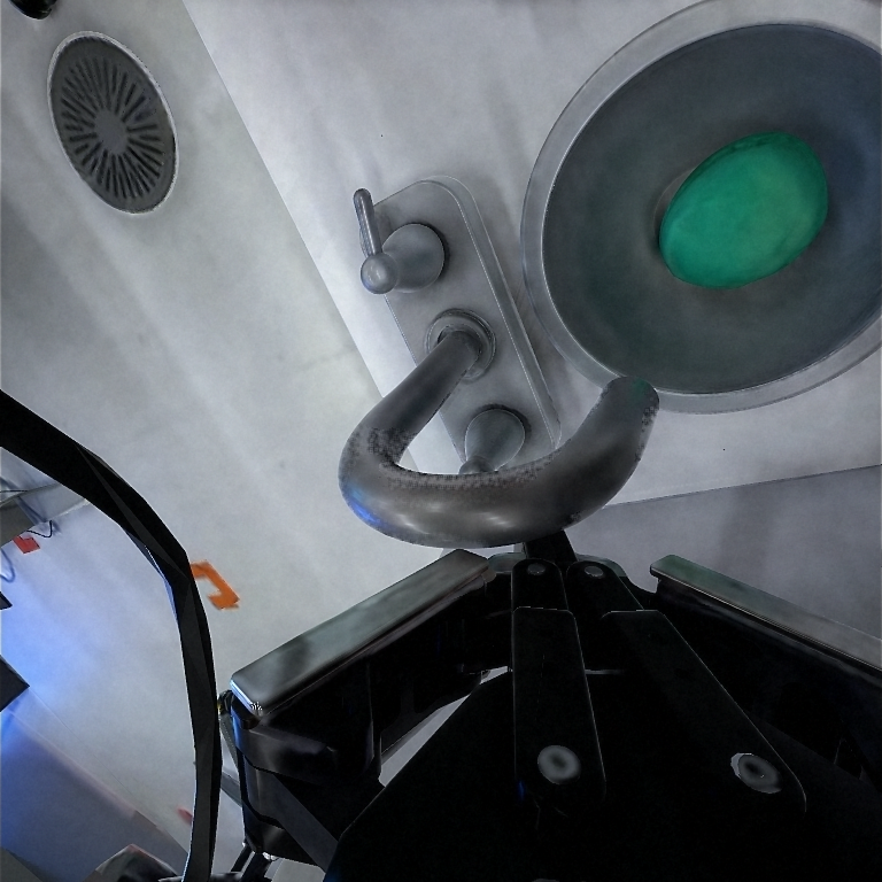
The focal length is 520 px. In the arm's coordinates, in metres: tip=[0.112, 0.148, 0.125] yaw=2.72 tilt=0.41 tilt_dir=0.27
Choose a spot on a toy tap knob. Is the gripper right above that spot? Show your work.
Toy tap knob: at (417, 254)
Where the gripper would land: (580, 382)
Offset right in the picture ≈ -0.073 m
Offset up in the picture ≈ 0.066 m
Picture right, in the arm's axes = (cos(yaw), sin(yaw)) = (cos(2.72), sin(2.72)) = (-0.912, 0.409)
Picture up, in the arm's axes = (-sin(yaw), cos(yaw)) = (-0.409, -0.912)
Move = offset right × picture right + offset up × picture up = -0.073 × (-0.912, 0.409) + 0.066 × (-0.409, -0.912) = (0.040, -0.090) m
Target = tip + move = (0.112, 0.148) + (0.040, -0.090) = (0.152, 0.058) m
Length of the move = √(0.040² + (-0.090)²) = 0.098 m
Lined up (within 0.02 m)? 0.098 ≥ 0.02, so no
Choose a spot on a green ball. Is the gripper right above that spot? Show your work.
Green ball: at (755, 176)
Where the gripper would land: (580, 382)
Offset right in the picture ≈ 0.054 m
Offset up in the picture ≈ 0.098 m
Picture right, in the arm's axes = (cos(yaw), sin(yaw)) = (cos(2.72), sin(2.72)) = (-0.912, 0.409)
Picture up, in the arm's axes = (-sin(yaw), cos(yaw)) = (-0.409, -0.912)
Move = offset right × picture right + offset up × picture up = 0.054 × (-0.912, 0.409) + 0.098 × (-0.409, -0.912) = (-0.089, -0.067) m
Target = tip + move = (0.112, 0.148) + (-0.089, -0.067) = (0.023, 0.081) m
Length of the move = √((-0.089)² + (-0.067)²) = 0.111 m
Lined up (within 0.02 m)? 0.111 ≥ 0.02, so no
